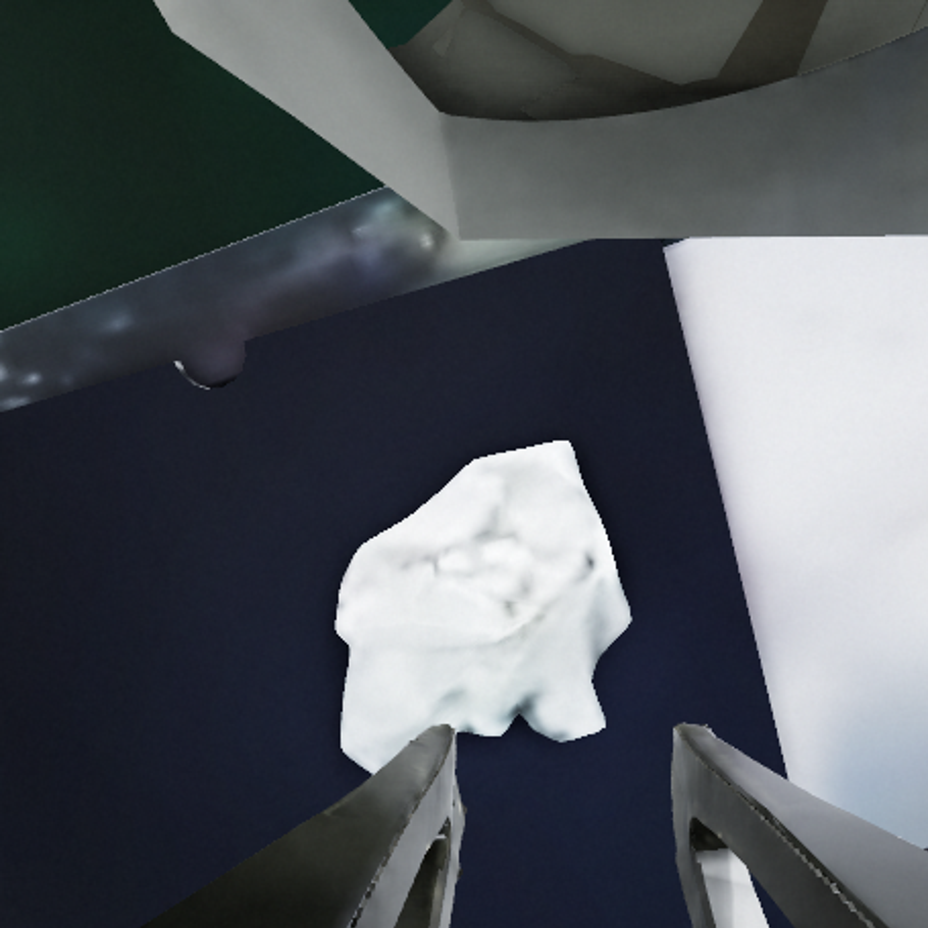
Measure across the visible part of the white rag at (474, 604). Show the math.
Actual span ≈ 12.2 cm
Opposite edges: (336, 628), (619, 581)
Apparent span = sqrt((619 - 336)^2 + (628 - 581)^2) = 287 px
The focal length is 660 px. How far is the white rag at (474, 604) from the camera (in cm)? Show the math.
Distance from the camera = focal length * actual span / apparent span = 660 * 12.2 / 287 = 28.1 cm
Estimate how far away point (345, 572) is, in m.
0.285
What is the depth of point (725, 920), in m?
0.083
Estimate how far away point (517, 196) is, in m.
0.018
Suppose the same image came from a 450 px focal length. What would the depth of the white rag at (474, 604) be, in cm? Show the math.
Distance from the camera = focal length * actual span / apparent span = 450 * 12.2 / 287 = 19.1 cm
